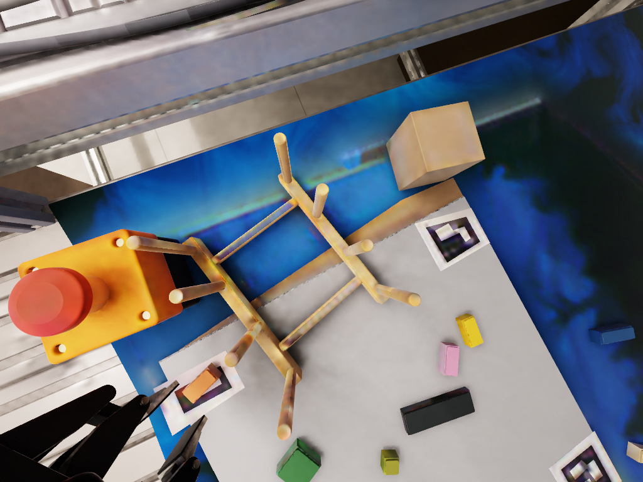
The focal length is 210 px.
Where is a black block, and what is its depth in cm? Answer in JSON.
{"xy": [454, 406], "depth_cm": 23.2}
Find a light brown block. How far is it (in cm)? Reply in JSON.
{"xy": [439, 155], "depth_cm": 20.2}
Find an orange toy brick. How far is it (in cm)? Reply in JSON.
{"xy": [201, 380], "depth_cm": 20.6}
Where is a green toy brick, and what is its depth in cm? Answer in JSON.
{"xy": [304, 459], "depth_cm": 21.0}
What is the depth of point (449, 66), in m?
0.77
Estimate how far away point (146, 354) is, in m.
0.22
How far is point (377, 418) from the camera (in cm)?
23.1
